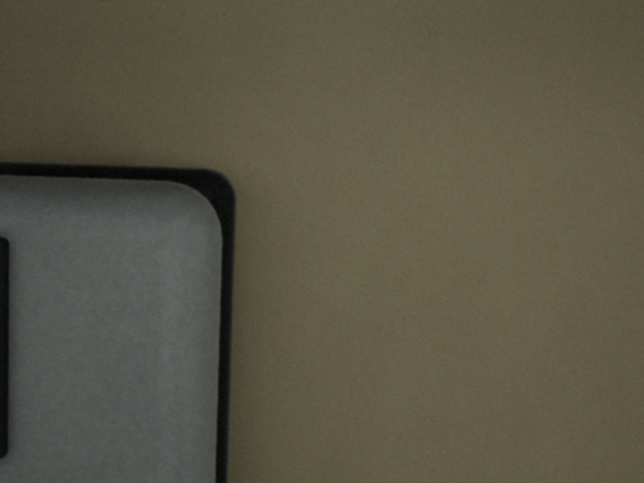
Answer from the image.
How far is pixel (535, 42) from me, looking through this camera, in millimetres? 853 millimetres
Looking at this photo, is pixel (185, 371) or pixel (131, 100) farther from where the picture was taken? Pixel (131, 100)
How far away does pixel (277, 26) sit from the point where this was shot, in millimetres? 840 millimetres
